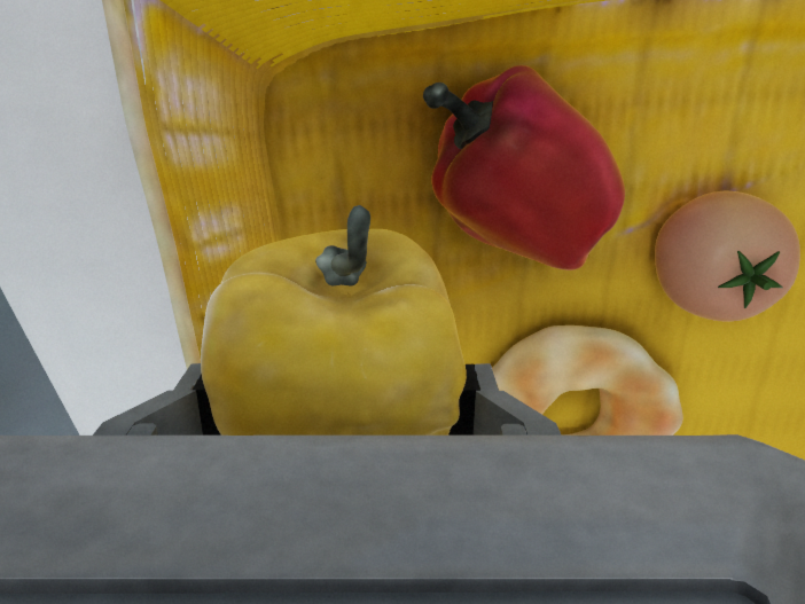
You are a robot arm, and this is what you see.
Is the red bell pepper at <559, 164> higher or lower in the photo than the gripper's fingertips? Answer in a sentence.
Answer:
The red bell pepper at <559, 164> is higher in the photo.
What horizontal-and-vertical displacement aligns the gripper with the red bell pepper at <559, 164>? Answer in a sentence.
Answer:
Lining the jaws up with the red bell pepper at <559, 164> requires a translation of 75 millimeters to the right and 56 millimeters up.
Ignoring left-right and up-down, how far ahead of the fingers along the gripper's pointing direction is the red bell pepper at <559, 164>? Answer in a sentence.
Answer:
Ignoring sideways offset, the red bell pepper at <559, 164> is ahead of the fingertips along the approach axis by 57 millimeters.
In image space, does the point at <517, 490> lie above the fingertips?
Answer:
No.
